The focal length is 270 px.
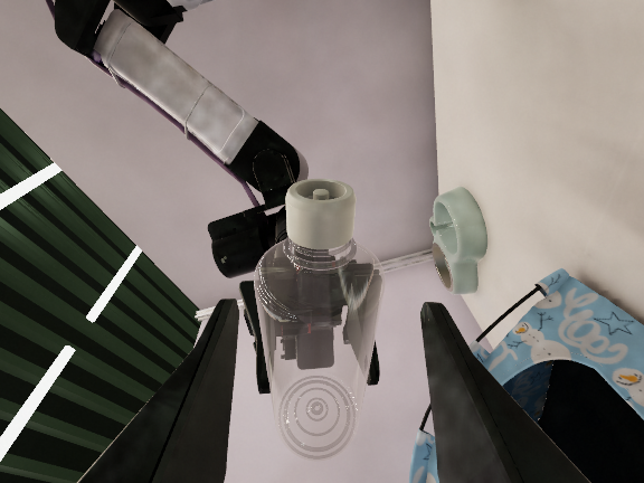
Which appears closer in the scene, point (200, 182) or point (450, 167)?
point (450, 167)

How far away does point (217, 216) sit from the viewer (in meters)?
0.817

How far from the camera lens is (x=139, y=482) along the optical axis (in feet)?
0.231

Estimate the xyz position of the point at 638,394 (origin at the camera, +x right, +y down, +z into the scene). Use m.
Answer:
(0.261, 0.126, 0.232)

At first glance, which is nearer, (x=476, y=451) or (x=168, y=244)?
(x=476, y=451)

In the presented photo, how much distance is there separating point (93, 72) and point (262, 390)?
757 mm

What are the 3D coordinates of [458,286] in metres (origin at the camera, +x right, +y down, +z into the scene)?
(0.326, 0.108, 0.662)

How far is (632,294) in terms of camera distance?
271mm

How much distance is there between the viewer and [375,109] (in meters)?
0.662

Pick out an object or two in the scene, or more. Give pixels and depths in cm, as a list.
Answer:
- pale green container (456, 220): 54.2 cm
- clear plastic bottle (318, 395): 12.5 cm

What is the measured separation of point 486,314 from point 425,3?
67.6 centimetres

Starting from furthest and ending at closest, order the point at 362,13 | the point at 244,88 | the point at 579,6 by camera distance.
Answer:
the point at 244,88 → the point at 362,13 → the point at 579,6

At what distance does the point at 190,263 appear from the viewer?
92.6cm

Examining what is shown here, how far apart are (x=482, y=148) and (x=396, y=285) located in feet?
1.814

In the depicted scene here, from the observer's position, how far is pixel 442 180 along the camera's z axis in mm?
691

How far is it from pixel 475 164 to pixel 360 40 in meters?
0.351

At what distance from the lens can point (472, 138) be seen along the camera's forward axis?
48.5 centimetres

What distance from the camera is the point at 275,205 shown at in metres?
0.274
